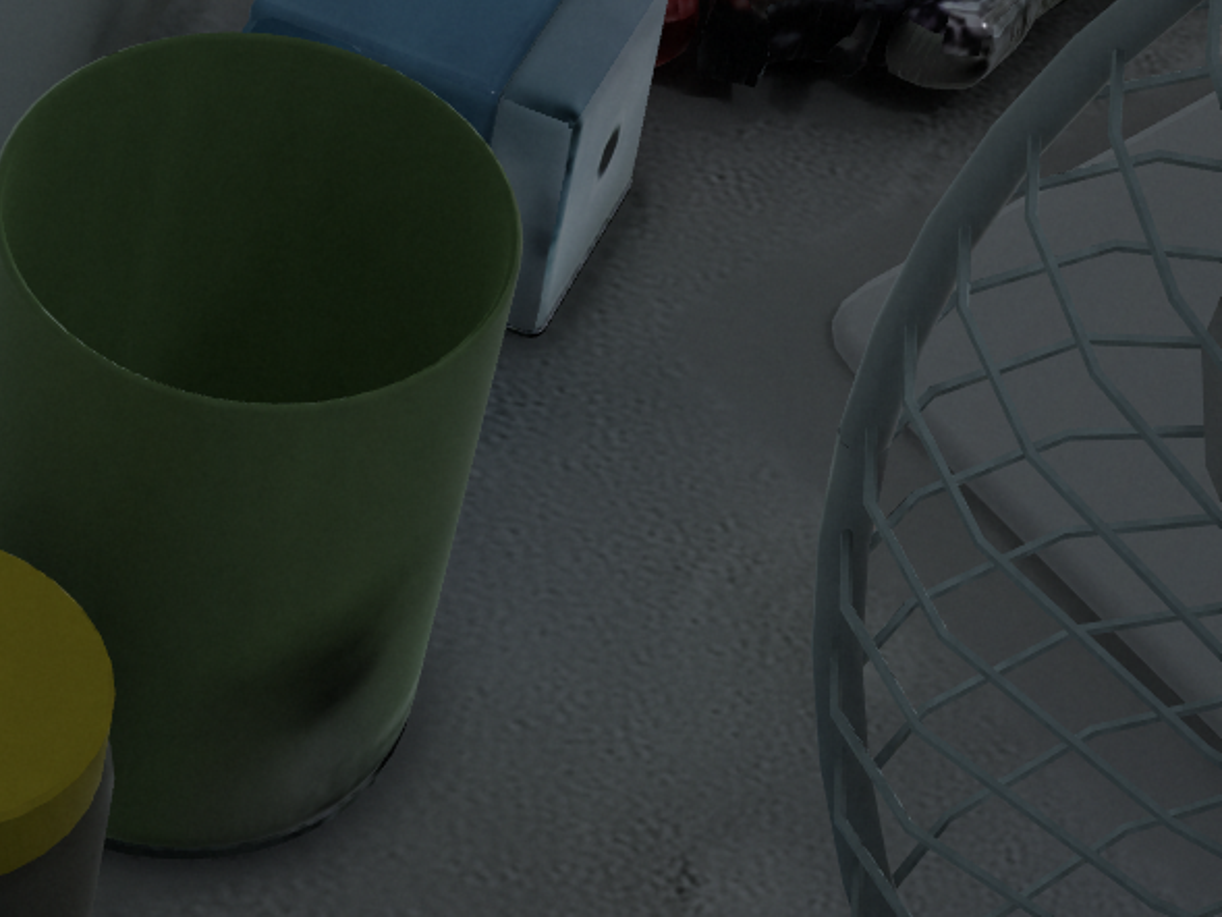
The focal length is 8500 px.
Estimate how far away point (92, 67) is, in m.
1.310
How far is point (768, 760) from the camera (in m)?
1.360
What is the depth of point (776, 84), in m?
1.479
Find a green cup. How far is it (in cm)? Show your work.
Pixel: (266, 453)
Edge pixels: (164, 858), (282, 35)
Size in pixels = sqrt((282 - 164)^2 + (858 - 35)^2) = 831 px
True size: about 13.0 cm
Distance from the camera = focal length * true size / size in pixels = 8500 * 13.0 / 831 = 133.0 cm
